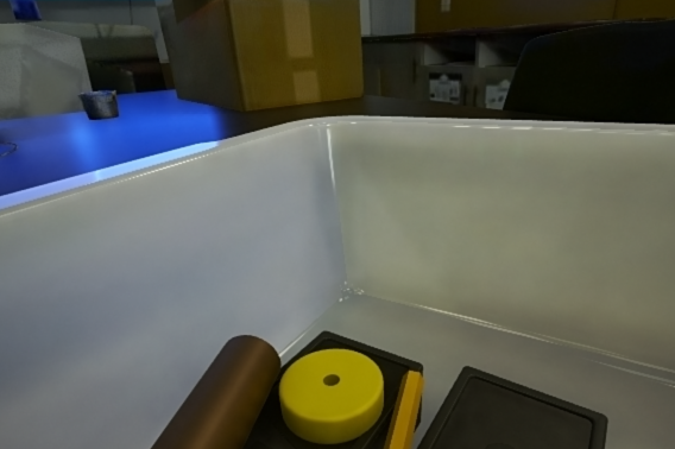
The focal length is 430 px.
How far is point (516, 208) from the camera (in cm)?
20.4
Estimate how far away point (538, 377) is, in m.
0.193
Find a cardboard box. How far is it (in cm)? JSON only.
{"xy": [239, 17], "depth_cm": 99.1}
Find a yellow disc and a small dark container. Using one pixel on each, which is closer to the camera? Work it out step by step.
Yellow disc: at (339, 390), depth ≈ 13.4 cm
Small dark container: at (100, 101), depth ≈ 103.2 cm
Compare the depths: 13.4 < 103.2
Answer: yellow disc
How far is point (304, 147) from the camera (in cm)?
22.5
